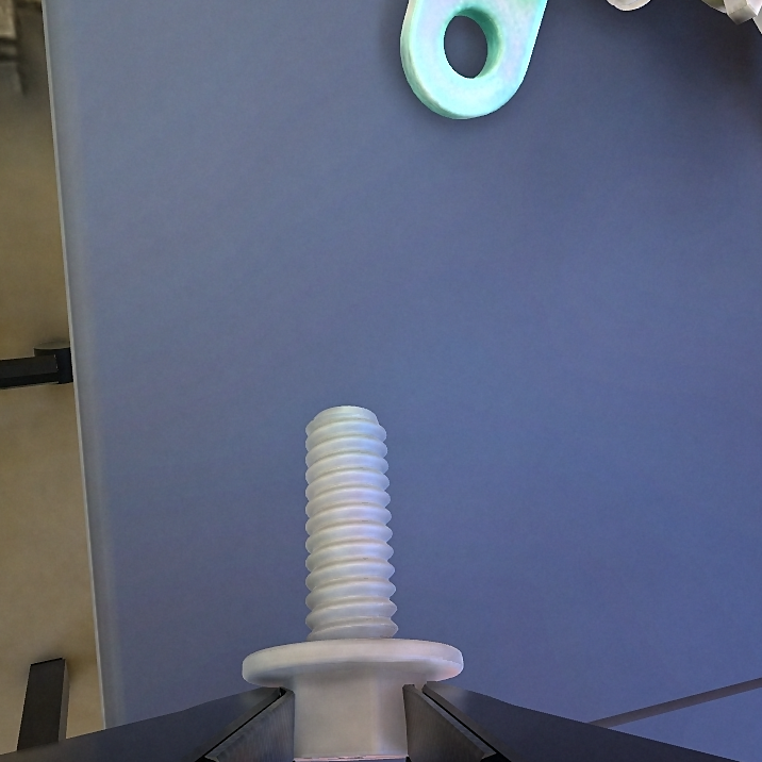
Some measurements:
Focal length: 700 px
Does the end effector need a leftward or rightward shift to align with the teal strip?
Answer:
Looks like right.
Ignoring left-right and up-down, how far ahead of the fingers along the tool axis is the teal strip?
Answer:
6.7 centimetres from the fingertips.
